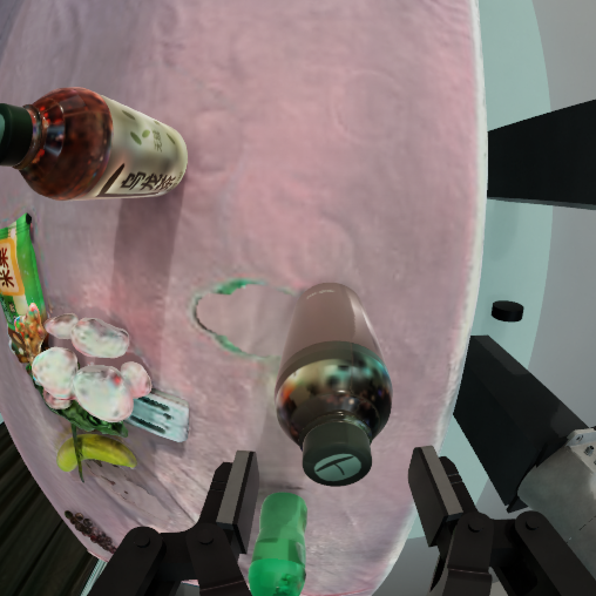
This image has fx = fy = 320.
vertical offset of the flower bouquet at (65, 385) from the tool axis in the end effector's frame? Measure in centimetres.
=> down: 6.1 centimetres
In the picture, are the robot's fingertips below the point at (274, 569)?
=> no
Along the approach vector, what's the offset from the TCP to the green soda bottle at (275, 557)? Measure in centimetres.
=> 8.2 centimetres
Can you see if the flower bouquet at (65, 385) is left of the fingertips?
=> yes
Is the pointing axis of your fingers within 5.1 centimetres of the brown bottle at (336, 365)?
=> yes
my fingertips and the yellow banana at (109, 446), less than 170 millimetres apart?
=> no
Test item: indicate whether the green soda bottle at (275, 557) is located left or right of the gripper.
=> left
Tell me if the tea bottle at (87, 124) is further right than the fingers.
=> no
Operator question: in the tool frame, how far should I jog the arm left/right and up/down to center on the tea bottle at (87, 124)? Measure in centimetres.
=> left: 12.2 centimetres and up: 14.3 centimetres
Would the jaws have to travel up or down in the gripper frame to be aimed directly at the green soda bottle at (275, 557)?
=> down
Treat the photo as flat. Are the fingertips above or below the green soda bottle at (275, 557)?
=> above
